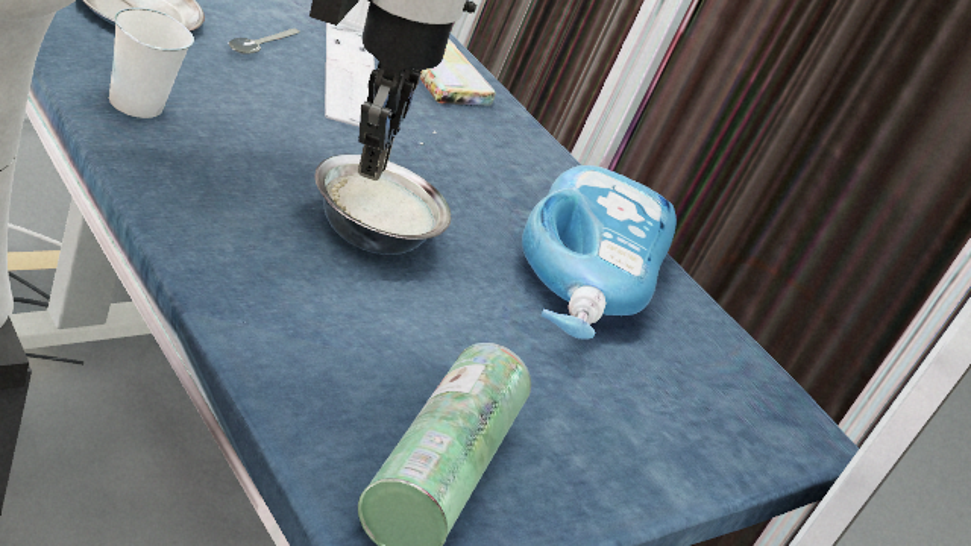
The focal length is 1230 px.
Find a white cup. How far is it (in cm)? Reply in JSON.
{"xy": [153, 32], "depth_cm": 121.4}
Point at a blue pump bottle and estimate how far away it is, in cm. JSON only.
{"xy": [615, 240], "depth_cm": 122.3}
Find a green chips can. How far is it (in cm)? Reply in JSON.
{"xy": [414, 508], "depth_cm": 84.8}
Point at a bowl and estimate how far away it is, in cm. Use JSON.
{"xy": [340, 220], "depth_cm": 113.5}
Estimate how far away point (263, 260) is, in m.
1.090
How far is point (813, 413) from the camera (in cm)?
121.8
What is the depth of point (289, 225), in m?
1.148
